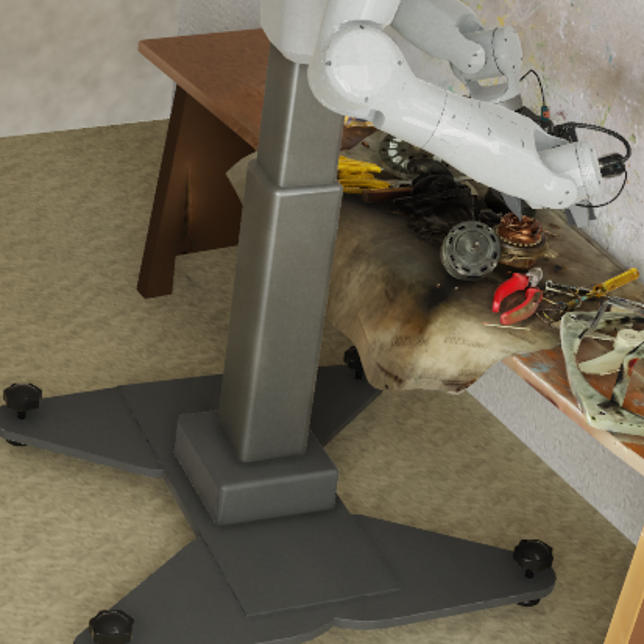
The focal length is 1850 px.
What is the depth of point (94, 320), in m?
3.583
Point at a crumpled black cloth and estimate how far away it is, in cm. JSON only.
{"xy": [434, 220], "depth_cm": 307.3}
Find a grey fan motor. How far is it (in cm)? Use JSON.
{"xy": [463, 261], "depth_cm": 291.7}
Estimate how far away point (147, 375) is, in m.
3.439
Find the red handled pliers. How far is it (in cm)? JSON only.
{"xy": [530, 301], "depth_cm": 286.1}
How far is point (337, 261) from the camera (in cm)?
303.4
